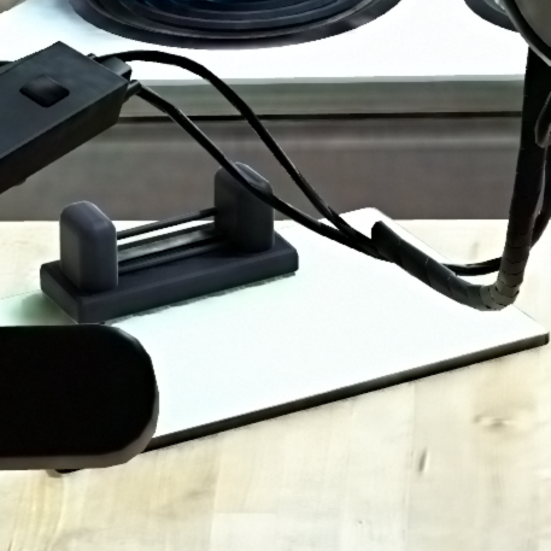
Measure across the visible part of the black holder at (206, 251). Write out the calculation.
True size ~ 13.7 cm
Edge pixels: (39, 274), (273, 216)
Size in pixels = sqrt((273 - 39)**2 + (274 - 216)**2) = 241 px
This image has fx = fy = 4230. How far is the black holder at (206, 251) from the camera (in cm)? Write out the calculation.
Depth = focal length * true size / size in pixels = 4230 * 13.7 / 241 = 240.5 cm
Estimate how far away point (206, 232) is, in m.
2.431
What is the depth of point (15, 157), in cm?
165.0
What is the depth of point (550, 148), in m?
1.547
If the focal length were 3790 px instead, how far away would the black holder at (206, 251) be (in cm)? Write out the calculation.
Depth = focal length * true size / size in pixels = 3790 * 13.7 / 241 = 215.4 cm
